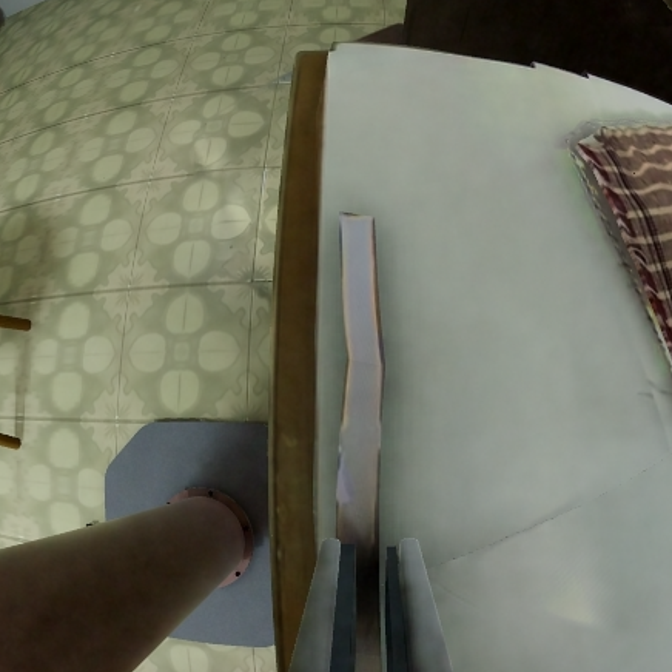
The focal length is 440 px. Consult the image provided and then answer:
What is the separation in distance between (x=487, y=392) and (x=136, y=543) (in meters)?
0.475

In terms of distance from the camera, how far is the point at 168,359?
0.917 metres

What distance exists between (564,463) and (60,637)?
354 mm

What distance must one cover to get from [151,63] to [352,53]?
1.415m

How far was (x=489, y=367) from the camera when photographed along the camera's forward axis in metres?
0.123

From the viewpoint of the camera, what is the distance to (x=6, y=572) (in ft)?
0.795

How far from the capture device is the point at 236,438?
2.793 feet

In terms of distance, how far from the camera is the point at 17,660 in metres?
0.180

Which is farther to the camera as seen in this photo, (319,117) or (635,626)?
(319,117)

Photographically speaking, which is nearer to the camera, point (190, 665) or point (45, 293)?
point (190, 665)

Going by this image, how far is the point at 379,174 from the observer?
0.141m

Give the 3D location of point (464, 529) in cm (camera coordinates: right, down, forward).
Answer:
(3.6, 5.4, 11.2)

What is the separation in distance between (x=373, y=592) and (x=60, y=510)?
105.4 centimetres

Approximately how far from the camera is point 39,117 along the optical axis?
1.155 meters

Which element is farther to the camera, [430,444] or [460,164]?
[460,164]

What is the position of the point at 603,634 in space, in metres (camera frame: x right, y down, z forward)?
(0.085, 0.093, 0.099)

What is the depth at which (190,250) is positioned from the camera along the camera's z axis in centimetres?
98.2
